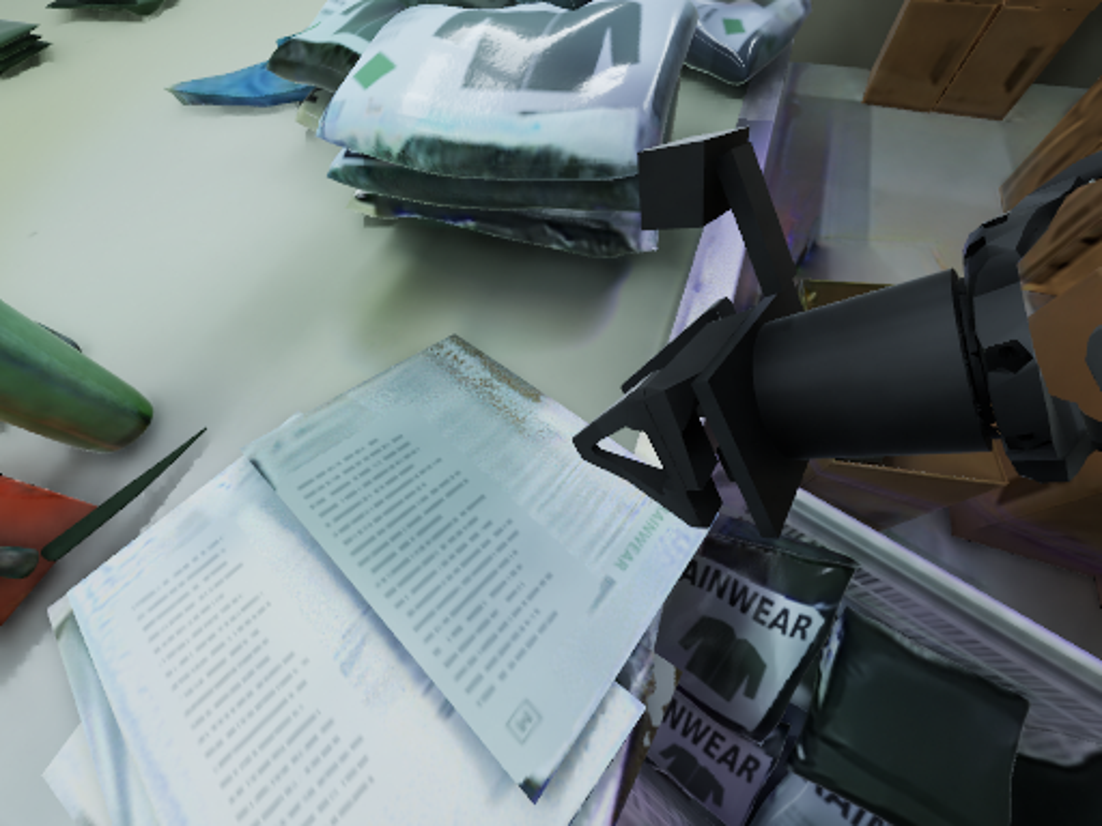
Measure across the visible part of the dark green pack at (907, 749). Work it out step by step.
Physical size ≈ 26.9 cm
Edges: (874, 814), (953, 660)
Apparent size = sqrt((953 - 874)^2 + (814 - 660)^2) = 173 px
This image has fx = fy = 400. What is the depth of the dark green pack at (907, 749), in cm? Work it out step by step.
Distance from the camera = focal length * physical size / apparent size = 400 * 26.9 / 173 = 62.2 cm
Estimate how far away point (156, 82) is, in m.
0.716
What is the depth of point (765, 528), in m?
0.143
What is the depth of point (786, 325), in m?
0.147
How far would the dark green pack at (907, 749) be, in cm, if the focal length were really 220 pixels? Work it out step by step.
Distance from the camera = focal length * physical size / apparent size = 220 * 26.9 / 173 = 34.2 cm
